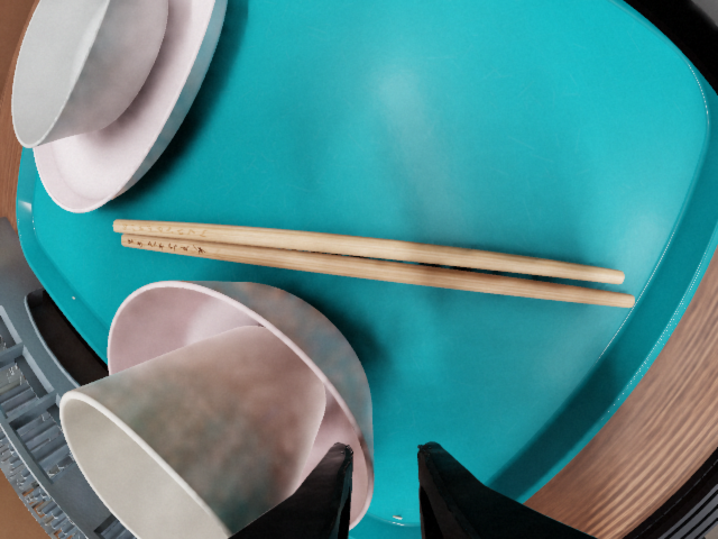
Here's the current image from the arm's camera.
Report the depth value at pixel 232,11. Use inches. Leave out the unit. 4.6
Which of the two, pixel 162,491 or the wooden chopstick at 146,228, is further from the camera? wooden chopstick at 146,228
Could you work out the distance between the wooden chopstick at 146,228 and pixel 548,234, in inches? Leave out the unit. 6.9
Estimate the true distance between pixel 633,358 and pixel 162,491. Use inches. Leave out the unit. 7.4
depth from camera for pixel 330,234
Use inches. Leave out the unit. 4.8
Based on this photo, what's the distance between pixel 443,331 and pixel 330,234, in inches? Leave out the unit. 2.2
